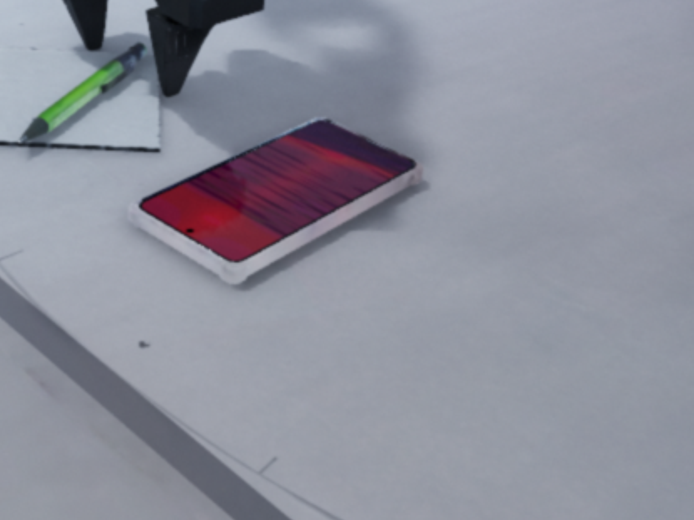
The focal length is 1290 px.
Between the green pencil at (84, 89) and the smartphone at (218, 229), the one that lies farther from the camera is the green pencil.
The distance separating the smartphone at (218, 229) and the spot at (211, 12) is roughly 14 cm.
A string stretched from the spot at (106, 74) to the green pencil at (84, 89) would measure 3 cm.
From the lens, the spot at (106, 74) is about 82 cm away.
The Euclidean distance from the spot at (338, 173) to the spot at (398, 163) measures 4 cm.
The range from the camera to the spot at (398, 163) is 78 cm.
